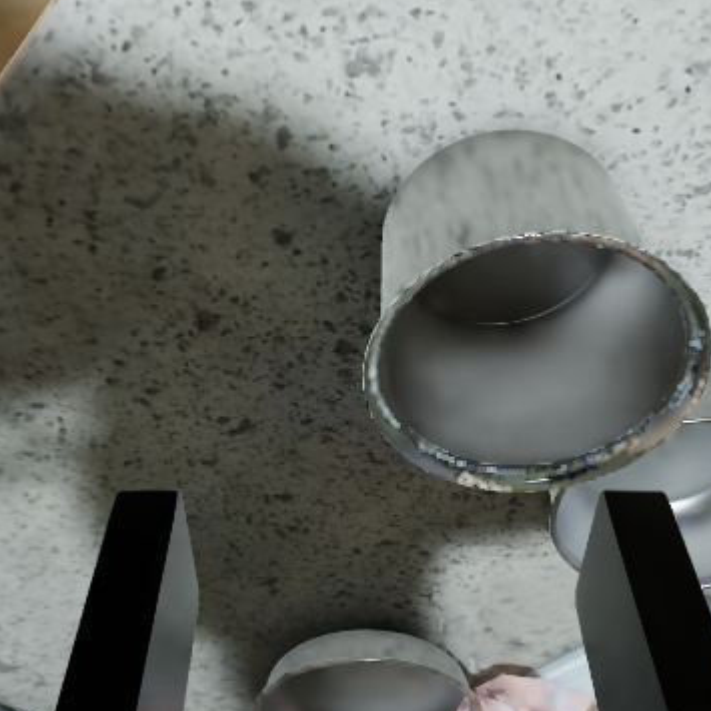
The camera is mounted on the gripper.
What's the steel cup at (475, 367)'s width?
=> Somewhere near 3.9 inches.
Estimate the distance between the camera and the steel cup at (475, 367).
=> Roughly 12.8 inches.
